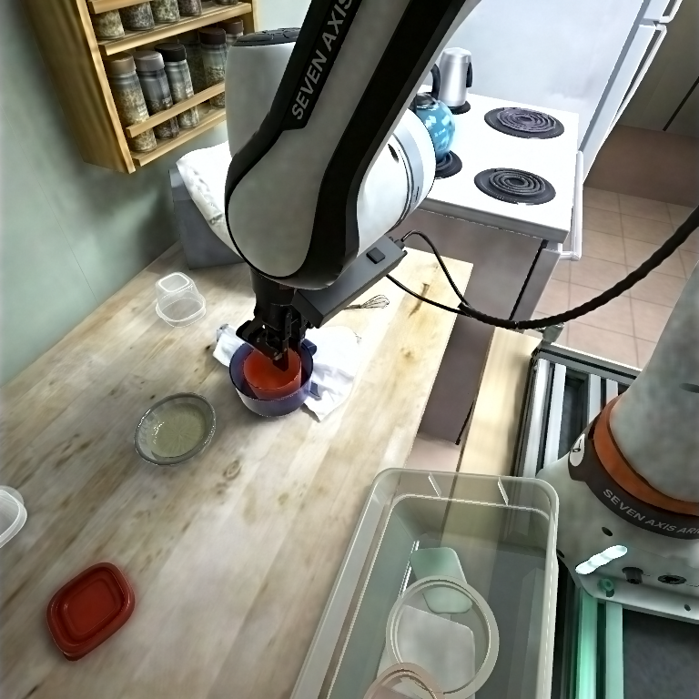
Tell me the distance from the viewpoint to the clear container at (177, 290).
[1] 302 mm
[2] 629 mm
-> 2
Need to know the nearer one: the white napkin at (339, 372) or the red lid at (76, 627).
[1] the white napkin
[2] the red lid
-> 2
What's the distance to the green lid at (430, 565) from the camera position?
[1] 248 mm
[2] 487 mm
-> 2
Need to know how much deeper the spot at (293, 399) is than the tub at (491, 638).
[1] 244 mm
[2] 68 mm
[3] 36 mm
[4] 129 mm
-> 4
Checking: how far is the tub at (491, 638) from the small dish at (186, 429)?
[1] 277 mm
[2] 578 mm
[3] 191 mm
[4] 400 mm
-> 4
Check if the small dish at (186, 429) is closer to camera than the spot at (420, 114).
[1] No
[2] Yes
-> 2
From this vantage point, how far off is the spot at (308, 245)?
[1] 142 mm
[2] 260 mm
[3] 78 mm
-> 2
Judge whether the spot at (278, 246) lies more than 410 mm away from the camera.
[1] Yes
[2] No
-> 2
